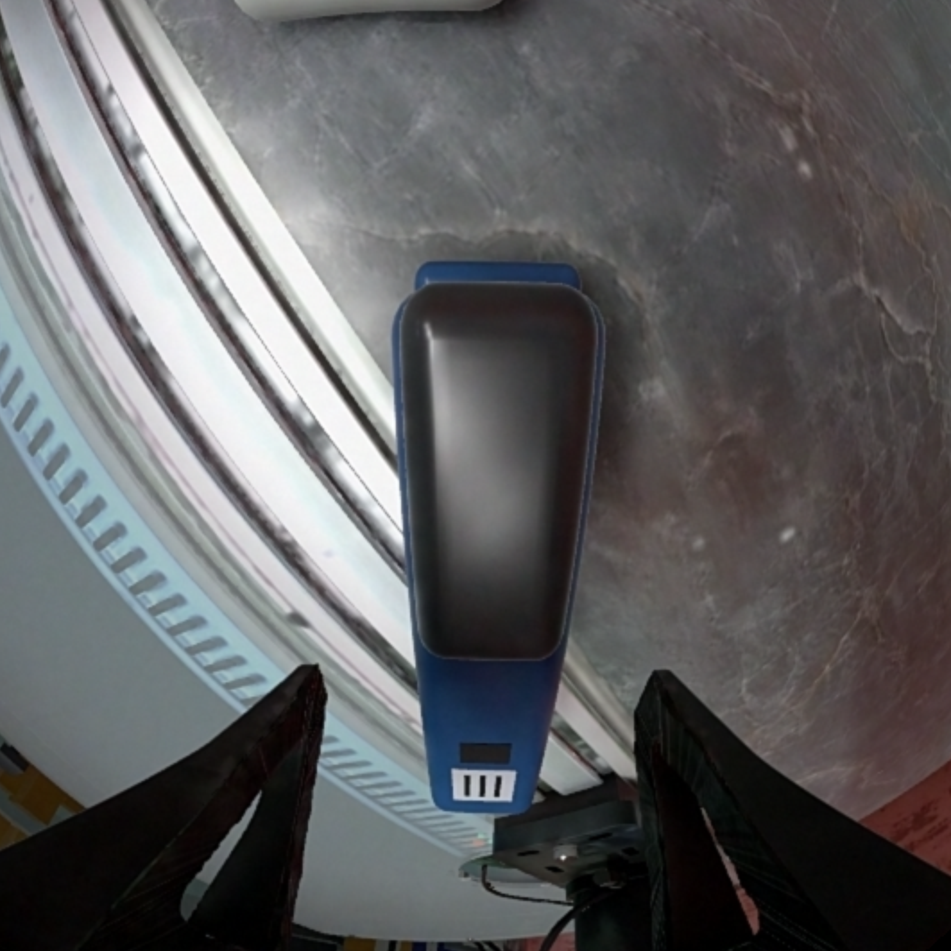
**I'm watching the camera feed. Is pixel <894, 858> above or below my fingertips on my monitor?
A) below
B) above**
A

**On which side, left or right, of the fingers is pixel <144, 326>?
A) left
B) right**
A

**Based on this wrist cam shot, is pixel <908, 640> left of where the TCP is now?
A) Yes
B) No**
B

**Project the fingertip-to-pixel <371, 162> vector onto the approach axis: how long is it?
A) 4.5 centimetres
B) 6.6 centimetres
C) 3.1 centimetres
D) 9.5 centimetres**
A

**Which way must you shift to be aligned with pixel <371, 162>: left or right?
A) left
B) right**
A

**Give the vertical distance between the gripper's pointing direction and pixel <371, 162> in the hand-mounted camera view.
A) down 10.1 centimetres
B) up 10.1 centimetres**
B

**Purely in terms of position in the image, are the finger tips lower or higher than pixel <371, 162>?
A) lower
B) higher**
A

